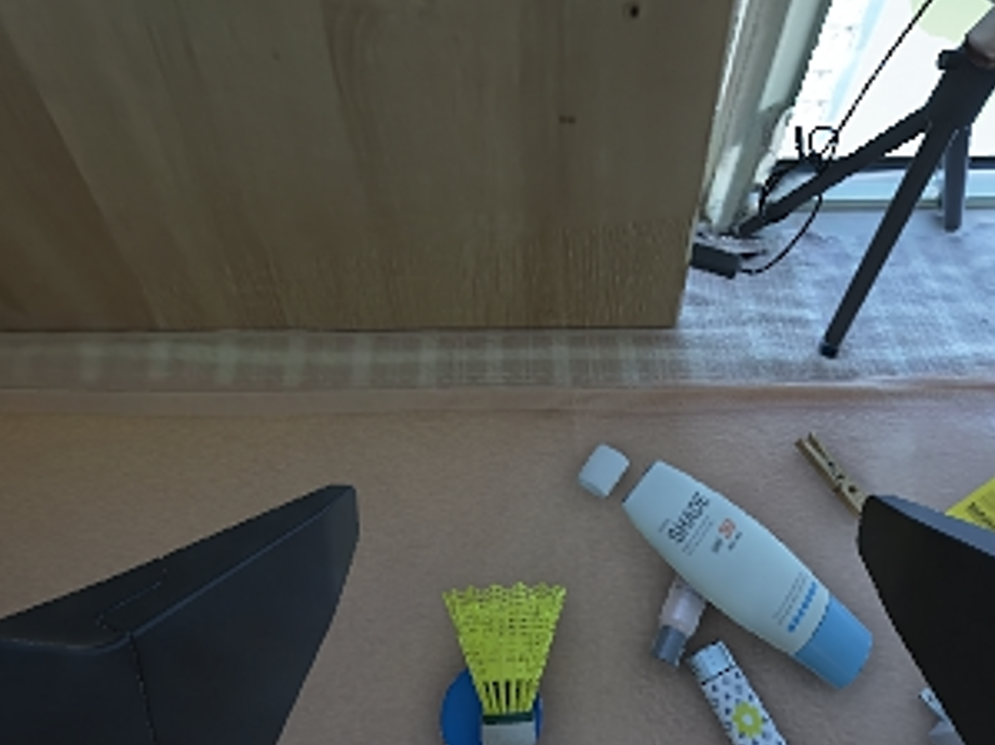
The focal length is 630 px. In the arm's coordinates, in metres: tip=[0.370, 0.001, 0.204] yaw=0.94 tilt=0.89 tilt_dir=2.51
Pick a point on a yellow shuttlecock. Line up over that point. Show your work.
Yellow shuttlecock: pixel (497, 740)
Spot straight below the gripper: (563, 716)
Gap right in the picture ~ -0.032 m
Gap up in the picture ~ -0.015 m
Picture right, in the arm's axes = (cos(yaw), sin(yaw)) = (cos(0.94), sin(0.94)) = (0.590, 0.808)
Picture up, in the arm's axes = (-sin(yaw), cos(yaw)) = (-0.808, 0.590)
Move = gap right * picture right + gap up * picture up = -0.032 * (0.590, 0.808) + (-0.015) * (-0.808, 0.590) = (-0.007, -0.035) m
New position = tip + move = (0.370, 0.001) + (-0.007, -0.035) = (0.363, -0.034) m
Distance to move = sqrt((-0.007)**2 + (-0.035)**2) = 0.036 m
Lined up before the move (within 0.02 m)? 0.036 >= 0.02, so no
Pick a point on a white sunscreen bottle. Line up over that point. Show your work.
White sunscreen bottle: pixel (703, 530)
Spot straight below the gripper: (563, 716)
Gap right in the picture ~ 0.077 m
Gap up in the picture ~ 0.088 m
Picture right, in the arm's axes = (cos(yaw), sin(yaw)) = (cos(0.94), sin(0.94)) = (0.590, 0.808)
Picture up, in the arm's axes = (-sin(yaw), cos(yaw)) = (-0.808, 0.590)
Move = gap right * picture right + gap up * picture up = 0.077 * (0.590, 0.808) + 0.088 * (-0.808, 0.590) = (-0.026, 0.114) m
New position = tip + move = (0.370, 0.001) + (-0.026, 0.114) = (0.344, 0.115) m
Distance to move = sqrt((-0.026)**2 + 0.114**2) = 0.117 m
Lined up before the move (within 0.02 m)? 0.117 >= 0.02, so no
